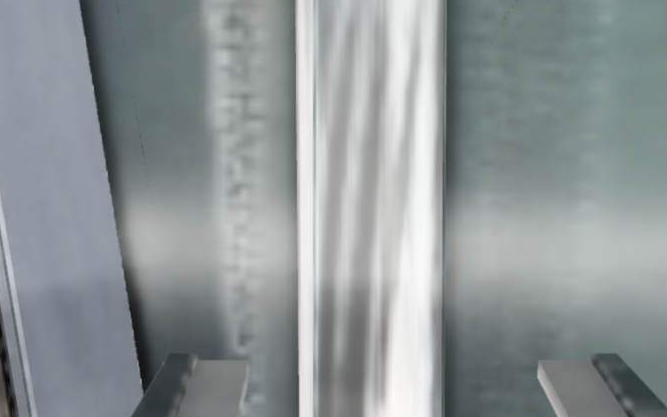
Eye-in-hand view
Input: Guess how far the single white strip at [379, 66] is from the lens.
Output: 0.181 m
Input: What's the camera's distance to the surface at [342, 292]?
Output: 0.183 m
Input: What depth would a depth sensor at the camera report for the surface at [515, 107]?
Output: 0.196 m
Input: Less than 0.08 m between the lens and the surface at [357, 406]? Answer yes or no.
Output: no
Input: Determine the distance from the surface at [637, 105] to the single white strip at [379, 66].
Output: 0.059 m
